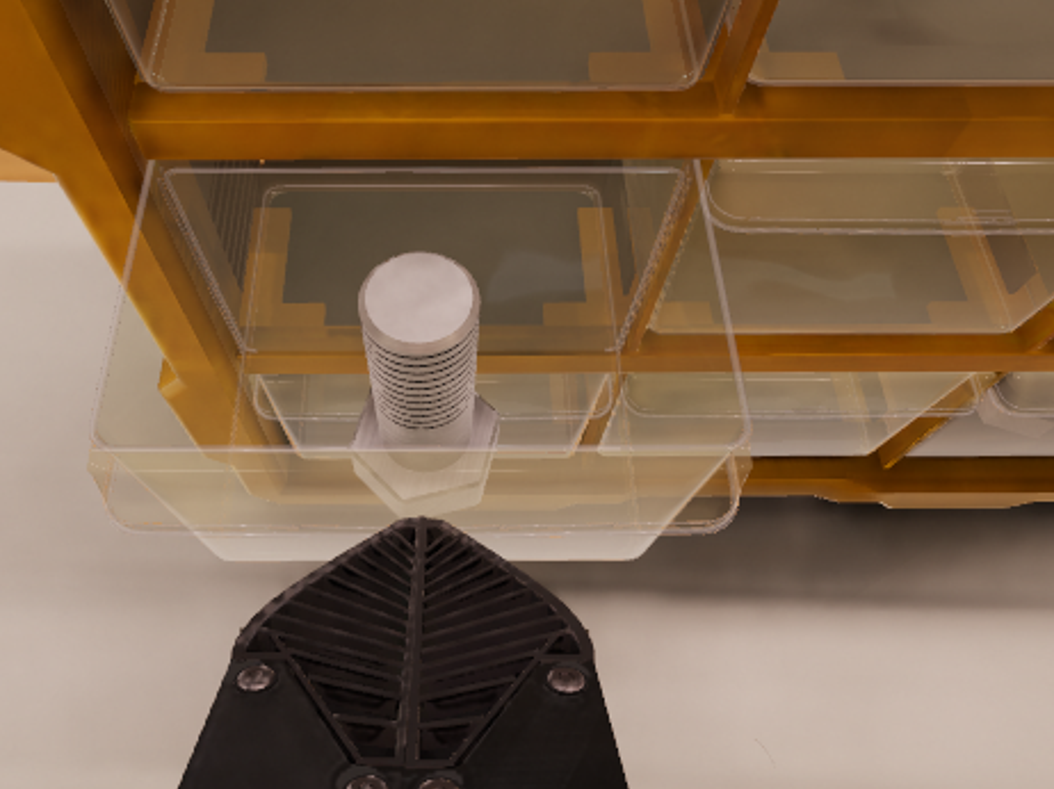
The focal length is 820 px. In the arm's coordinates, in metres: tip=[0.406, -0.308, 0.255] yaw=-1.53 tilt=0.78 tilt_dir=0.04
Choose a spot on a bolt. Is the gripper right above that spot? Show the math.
Bolt: pixel (420, 297)
Spot straight below the gripper: (435, 702)
Offset right in the image ≈ -0.001 m
Offset up in the image ≈ 0.051 m
Image right, in the arm's axes = (cos(yaw), sin(yaw)) = (cos(-1.53), sin(-1.53)) = (0.041, -0.999)
Image up, in the arm's axes = (-sin(yaw), cos(yaw)) = (0.999, 0.041)
Move = offset right · image right + offset up · image up = -0.001 · (0.041, -0.999) + 0.051 · (0.999, 0.041) = (0.051, 0.003) m
Target = tip + move = (0.406, -0.308) + (0.051, 0.003) = (0.457, -0.305) m
Length of the move = √(0.051² + 0.003²) = 0.051 m
Lined up (within 0.02 m)? 0.051 ≥ 0.02, so no
